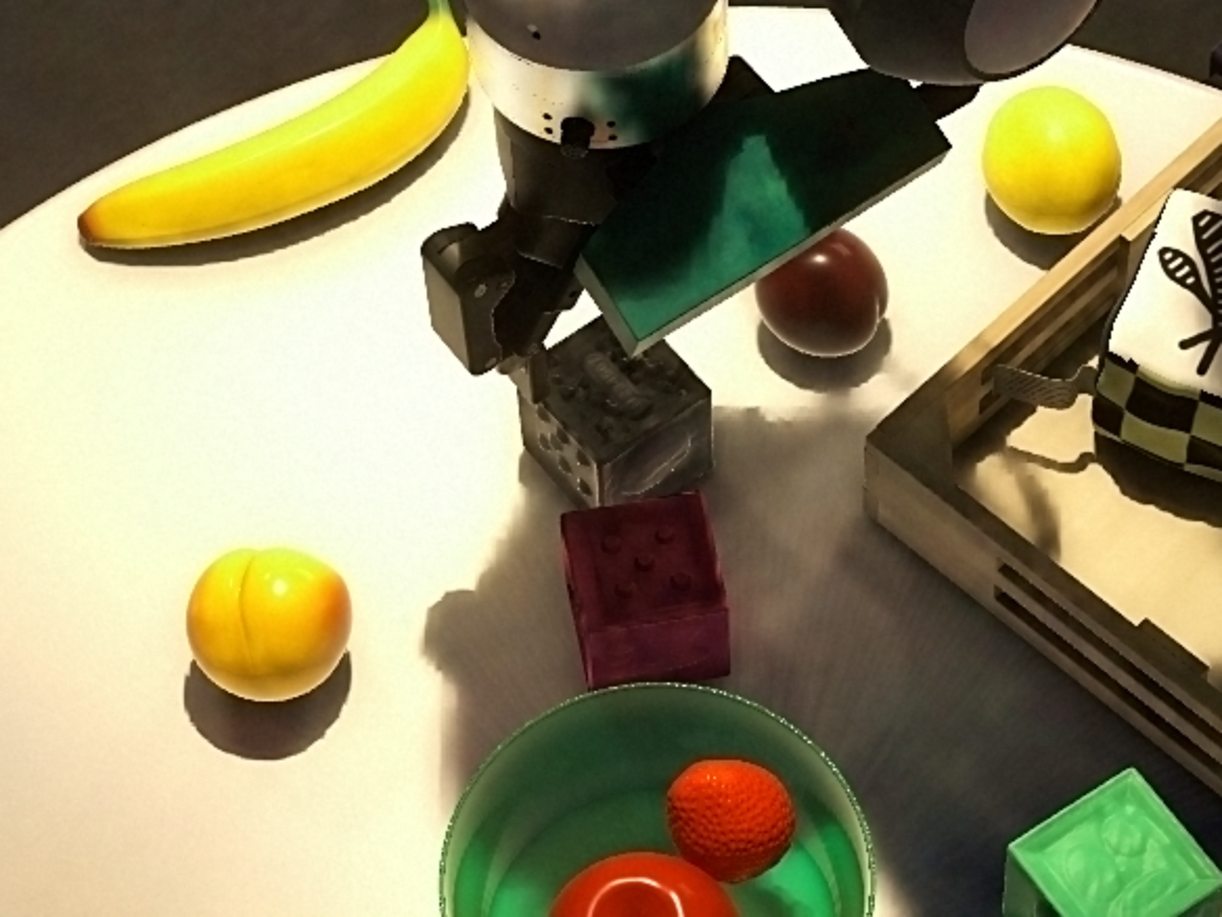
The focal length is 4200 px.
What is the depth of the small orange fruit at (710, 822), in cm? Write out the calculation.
Physical size ~ 4.6 cm
Endpoints: (665, 822), (794, 822)
Size in the image = 794 - 665 = 129 px
Depth = focal length * physical size / size in the image = 4200 * 4.6 / 129 = 149.8 cm
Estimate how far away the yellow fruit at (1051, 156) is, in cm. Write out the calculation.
Physical size ~ 5.9 cm
Endpoints: (1051, 86), (1051, 233)
Size in the image = 233 - 86 = 147 px
Depth = focal length * physical size / size in the image = 4200 * 5.9 / 147 = 168.6 cm
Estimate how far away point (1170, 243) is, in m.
1.594
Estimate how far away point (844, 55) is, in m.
1.755
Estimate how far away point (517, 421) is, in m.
1.662
